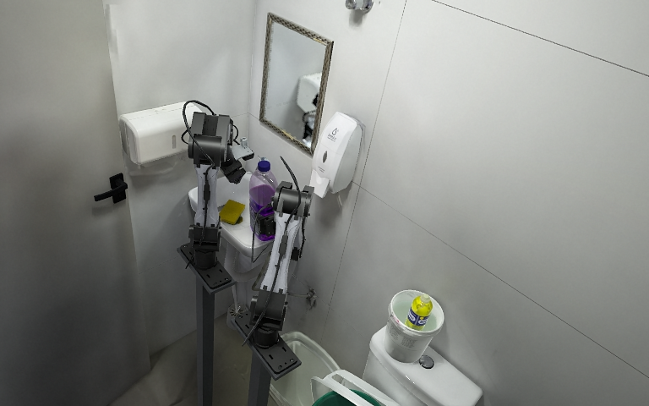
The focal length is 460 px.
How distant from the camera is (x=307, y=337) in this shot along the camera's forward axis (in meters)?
1.831

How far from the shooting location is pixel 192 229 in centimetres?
128.8

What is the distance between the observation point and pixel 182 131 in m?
1.460

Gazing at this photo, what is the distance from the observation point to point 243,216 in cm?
183.4

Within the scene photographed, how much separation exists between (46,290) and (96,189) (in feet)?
1.163

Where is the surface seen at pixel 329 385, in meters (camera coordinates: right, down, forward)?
(0.014, 0.559, 1.398)

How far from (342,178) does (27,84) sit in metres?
0.872

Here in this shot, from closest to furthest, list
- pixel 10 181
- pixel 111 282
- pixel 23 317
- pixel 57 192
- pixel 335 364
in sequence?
1. pixel 10 181
2. pixel 57 192
3. pixel 23 317
4. pixel 111 282
5. pixel 335 364

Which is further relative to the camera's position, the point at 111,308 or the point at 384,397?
the point at 111,308

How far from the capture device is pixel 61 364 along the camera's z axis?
63.12 inches

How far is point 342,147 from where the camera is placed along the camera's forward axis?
1.367 meters

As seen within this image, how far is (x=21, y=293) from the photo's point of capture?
4.400ft

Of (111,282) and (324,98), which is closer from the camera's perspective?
(324,98)

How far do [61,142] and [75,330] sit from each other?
0.721m

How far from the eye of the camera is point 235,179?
1584mm

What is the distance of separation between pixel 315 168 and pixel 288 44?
1.395 ft

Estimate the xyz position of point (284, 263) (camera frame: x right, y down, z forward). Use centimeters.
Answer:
(-9.9, 14.9, 112.1)
